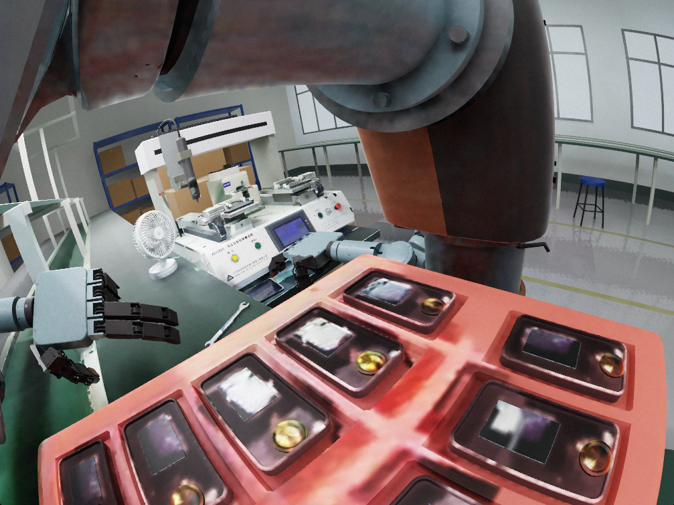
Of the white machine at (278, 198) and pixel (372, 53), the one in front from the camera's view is pixel (372, 53).
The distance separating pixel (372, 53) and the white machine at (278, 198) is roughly 888 mm.
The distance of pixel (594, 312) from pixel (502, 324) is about 1762 mm.
